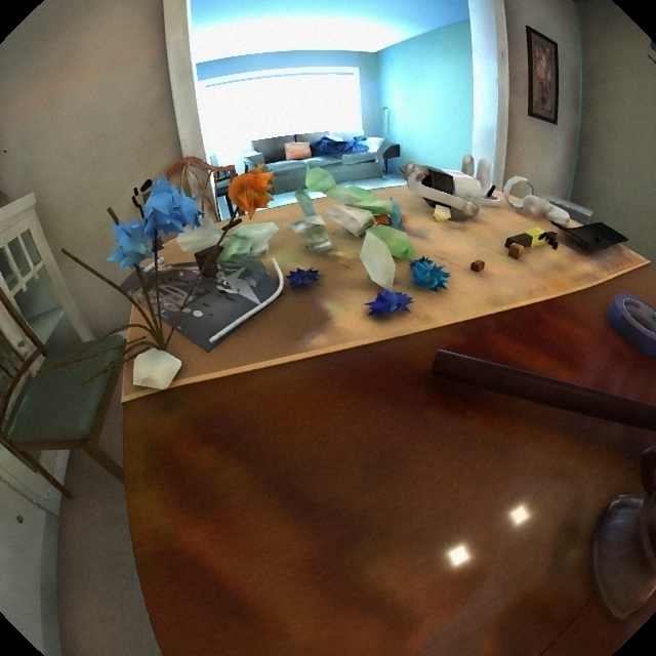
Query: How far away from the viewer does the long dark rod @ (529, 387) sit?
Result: Approximately 17.9 cm.
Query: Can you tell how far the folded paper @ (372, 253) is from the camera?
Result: Close to 32.1 cm.
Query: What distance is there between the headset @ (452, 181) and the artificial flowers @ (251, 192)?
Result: 46.8 cm
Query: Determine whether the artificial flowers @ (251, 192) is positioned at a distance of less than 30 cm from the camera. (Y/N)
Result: Y.
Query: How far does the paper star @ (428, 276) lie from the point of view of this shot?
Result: Depth: 32.8 cm.
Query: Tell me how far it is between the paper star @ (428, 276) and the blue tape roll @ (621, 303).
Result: It's about 27.9 cm.
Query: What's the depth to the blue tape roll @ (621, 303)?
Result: 25.5 cm or so.
